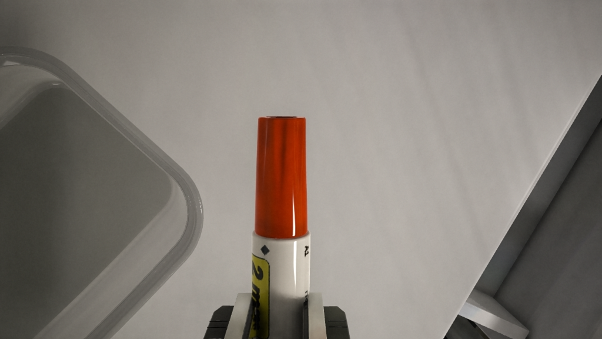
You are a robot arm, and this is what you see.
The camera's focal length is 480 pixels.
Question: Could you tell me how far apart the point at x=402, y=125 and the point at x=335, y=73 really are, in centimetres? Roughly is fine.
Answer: 5 cm

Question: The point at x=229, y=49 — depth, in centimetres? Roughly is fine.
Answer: 24 cm

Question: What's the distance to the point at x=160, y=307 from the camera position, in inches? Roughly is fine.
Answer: 10 in

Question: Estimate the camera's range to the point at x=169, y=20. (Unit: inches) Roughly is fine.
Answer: 9 in

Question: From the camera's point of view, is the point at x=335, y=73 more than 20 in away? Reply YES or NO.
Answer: NO

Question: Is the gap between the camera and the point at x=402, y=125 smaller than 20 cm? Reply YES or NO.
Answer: NO

